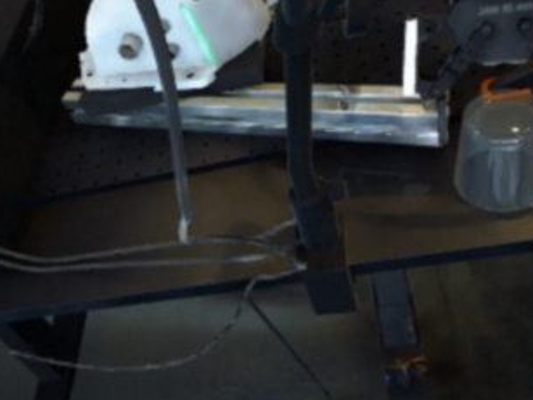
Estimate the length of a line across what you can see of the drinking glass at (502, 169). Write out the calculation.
True size ≈ 10.1 cm
Edge pixels: (502, 90), (502, 212)
Size in the image = 212 - 90 = 122 px
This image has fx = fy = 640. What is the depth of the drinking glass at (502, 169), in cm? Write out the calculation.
Depth = focal length · true size / size in the image = 640 · 10.1 / 122 = 53.0 cm
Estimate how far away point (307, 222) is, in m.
0.530
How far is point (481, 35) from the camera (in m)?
0.474
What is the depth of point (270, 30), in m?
0.794
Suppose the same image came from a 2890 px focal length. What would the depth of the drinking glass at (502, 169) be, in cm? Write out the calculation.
Depth = focal length · true size / size in the image = 2890 · 10.1 / 122 = 239.3 cm
